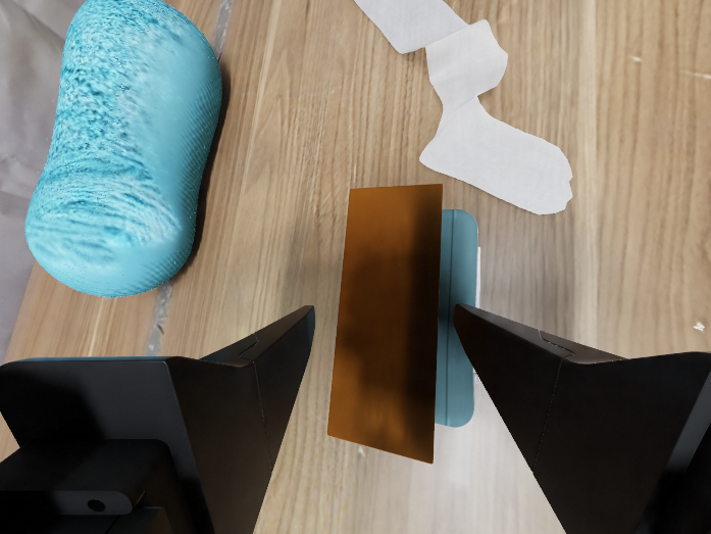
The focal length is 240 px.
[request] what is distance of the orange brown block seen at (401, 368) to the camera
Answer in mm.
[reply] 89
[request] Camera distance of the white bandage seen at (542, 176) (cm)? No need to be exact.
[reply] 16
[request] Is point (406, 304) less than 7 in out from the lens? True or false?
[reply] true
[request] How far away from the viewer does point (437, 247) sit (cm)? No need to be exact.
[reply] 9
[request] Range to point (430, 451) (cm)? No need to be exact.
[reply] 8
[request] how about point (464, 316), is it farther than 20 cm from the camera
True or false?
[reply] false
